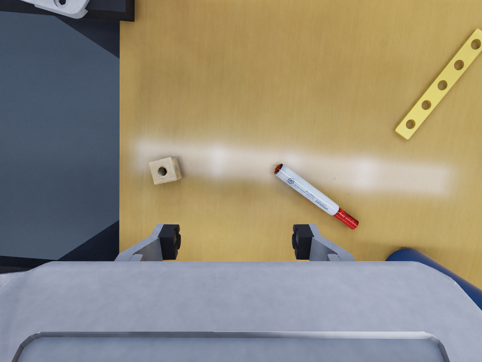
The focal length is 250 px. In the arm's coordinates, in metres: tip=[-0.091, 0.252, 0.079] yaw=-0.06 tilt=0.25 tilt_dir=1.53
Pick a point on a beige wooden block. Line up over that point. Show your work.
Beige wooden block: at (169, 165)
Spot straight below the gripper: (239, 185)
Offset right in the image ≈ -0.089 m
Offset up in the image ≈ 0.031 m
Image right, in the arm's axes = (cos(yaw), sin(yaw)) = (cos(-0.06), sin(-0.06)) = (0.998, -0.060)
Image up, in the arm's axes = (-sin(yaw), cos(yaw)) = (0.060, 0.998)
Move = offset right · image right + offset up · image up = -0.089 · (0.998, -0.060) + 0.031 · (0.060, 0.998) = (-0.087, 0.036) m
Target = tip + move = (-0.091, 0.252) + (-0.087, 0.036) = (-0.178, 0.288) m
Length of the move = √((-0.087)² + 0.036²) = 0.094 m
Already lined up (within 0.02 m)? 0.094 ≥ 0.02, so no
